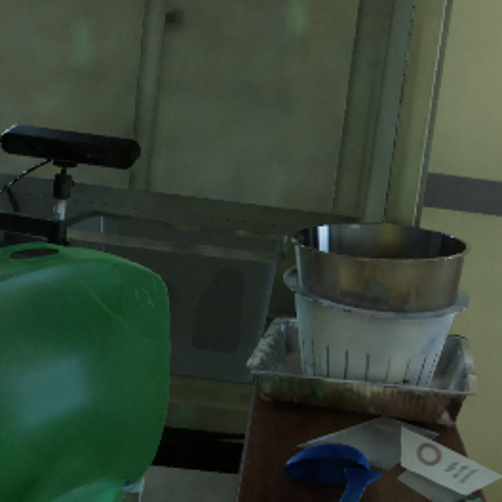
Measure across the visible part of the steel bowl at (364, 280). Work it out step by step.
Real span ≈ 22.3 cm
Opposite edges: (296, 259), (462, 274)
Apparent span = √((462 - 296)² + (274 - 259)²) = 167 px
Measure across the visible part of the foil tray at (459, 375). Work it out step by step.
Real span ≈ 26.9 cm
Opposite edges: (258, 385), (461, 406)
Apparent span = √((461 - 258)² + (406 - 385)²) = 204 px
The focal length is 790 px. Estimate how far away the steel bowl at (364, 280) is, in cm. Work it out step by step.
Depth = focal length × real span / apparent span = 790 × 22.3 / 167 = 105.5 cm
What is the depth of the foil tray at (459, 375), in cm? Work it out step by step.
Depth = focal length × real span / apparent span = 790 × 26.9 / 204 = 104.2 cm
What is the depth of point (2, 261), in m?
0.583
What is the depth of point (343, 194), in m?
1.665
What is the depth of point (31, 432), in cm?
55.6
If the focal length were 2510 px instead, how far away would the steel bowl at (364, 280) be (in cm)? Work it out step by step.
Depth = focal length × real span / apparent span = 2510 × 22.3 / 167 = 335.2 cm
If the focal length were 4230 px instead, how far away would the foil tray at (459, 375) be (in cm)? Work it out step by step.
Depth = focal length × real span / apparent span = 4230 × 26.9 / 204 = 557.8 cm
